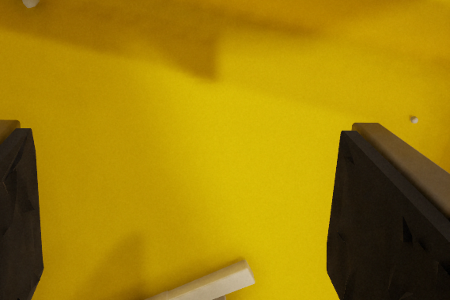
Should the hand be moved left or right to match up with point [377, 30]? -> right
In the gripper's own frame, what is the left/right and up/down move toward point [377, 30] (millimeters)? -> right 46 / up 19
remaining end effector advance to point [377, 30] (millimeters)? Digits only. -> 51
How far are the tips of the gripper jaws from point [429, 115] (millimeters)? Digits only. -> 96
